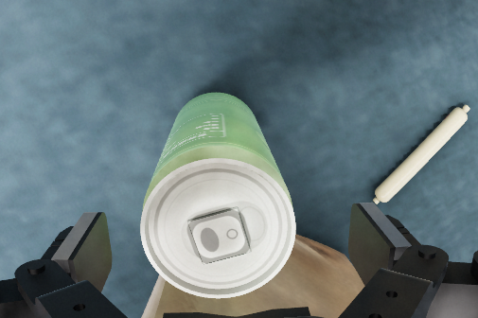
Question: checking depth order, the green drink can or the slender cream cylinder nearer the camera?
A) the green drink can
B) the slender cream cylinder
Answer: A)

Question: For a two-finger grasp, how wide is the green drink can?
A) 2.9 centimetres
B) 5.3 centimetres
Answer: B)

